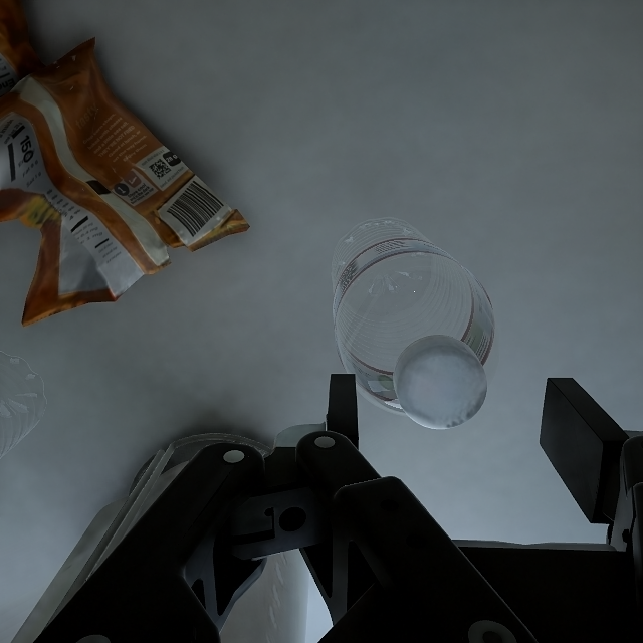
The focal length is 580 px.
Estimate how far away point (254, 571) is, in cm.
11.7
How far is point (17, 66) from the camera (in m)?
0.322
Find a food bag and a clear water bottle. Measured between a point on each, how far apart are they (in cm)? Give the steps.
Food bag: at (121, 209), depth ≈ 30.3 cm
Clear water bottle: at (414, 285), depth ≈ 20.0 cm
Gap in the image plane ≈ 14.5 cm
Depth gap = 30.3 - 20.0 = 10.3 cm
Distance = √(gap in the image plane² + depth gap²) = √(14.5² + 10.3²) = 17.8 cm
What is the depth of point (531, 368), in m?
0.380
